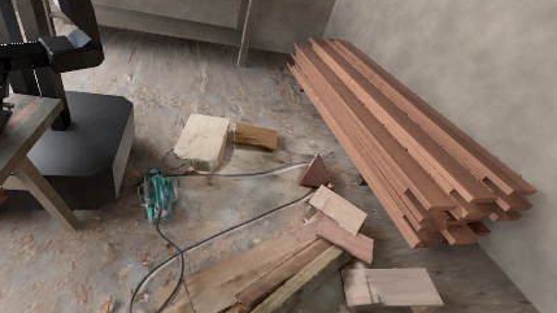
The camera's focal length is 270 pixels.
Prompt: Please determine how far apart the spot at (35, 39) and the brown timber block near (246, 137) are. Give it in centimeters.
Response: 115.1 centimeters

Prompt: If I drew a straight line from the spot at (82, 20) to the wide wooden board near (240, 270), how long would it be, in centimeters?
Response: 105.4 centimeters

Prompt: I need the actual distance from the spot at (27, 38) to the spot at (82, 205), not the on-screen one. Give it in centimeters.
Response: 65.8 centimeters

